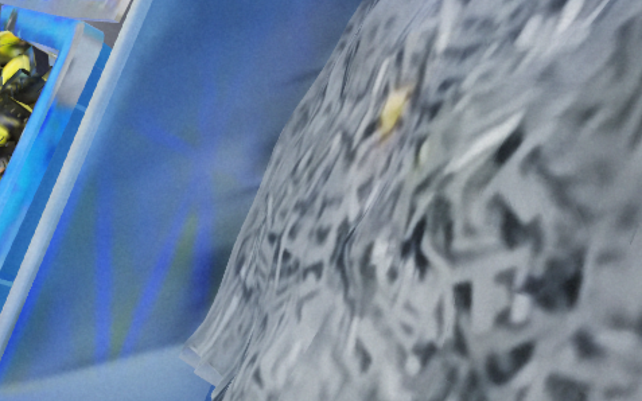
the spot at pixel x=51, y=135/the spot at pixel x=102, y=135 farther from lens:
The spot at pixel x=51, y=135
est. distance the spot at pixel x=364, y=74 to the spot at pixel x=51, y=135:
16.7 centimetres
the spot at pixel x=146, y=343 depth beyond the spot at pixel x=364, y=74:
4.9 centimetres
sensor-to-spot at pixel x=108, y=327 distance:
36.2 centimetres
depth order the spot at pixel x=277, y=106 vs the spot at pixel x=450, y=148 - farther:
The spot at pixel x=277, y=106
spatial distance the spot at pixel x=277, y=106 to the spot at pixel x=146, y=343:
10.1 centimetres
